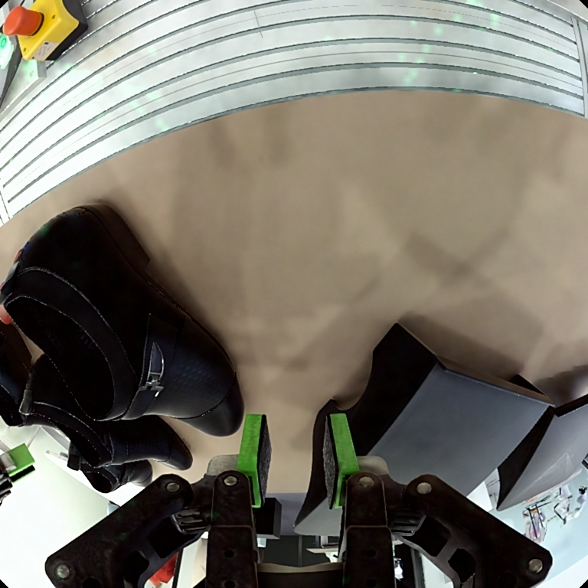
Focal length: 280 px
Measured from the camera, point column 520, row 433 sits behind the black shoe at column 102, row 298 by 0.08 m.
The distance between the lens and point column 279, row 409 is 0.29 m.
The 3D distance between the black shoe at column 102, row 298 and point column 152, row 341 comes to 0.04 m.
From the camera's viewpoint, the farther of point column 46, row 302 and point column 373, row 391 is point column 373, row 391.
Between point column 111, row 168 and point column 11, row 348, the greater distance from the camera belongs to point column 11, row 348.
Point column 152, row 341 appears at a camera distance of 0.16 m.
